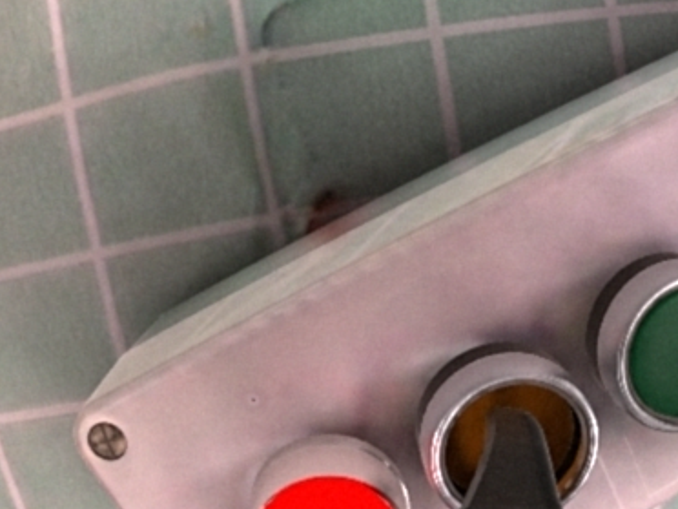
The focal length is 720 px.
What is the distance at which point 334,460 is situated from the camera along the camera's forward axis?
4.10 inches

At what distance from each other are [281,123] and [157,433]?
8.1 centimetres

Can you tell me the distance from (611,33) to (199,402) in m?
0.128

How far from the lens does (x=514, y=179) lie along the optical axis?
0.351 ft

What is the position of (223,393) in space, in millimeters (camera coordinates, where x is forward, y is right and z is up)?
(111, -18, -21)

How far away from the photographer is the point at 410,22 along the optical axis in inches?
6.37

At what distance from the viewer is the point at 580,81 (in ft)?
0.539

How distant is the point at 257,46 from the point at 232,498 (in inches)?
3.95

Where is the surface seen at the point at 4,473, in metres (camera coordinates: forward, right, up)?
(0.180, -0.094, -0.059)

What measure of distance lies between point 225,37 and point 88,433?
0.310ft

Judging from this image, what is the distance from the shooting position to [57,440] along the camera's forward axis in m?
0.179

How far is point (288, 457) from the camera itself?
0.356 ft

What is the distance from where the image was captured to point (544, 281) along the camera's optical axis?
108mm

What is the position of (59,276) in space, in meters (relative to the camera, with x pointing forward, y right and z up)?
(0.171, -0.070, -0.005)

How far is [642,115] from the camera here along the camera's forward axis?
0.105 metres

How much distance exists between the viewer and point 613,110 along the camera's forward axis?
4.75 inches
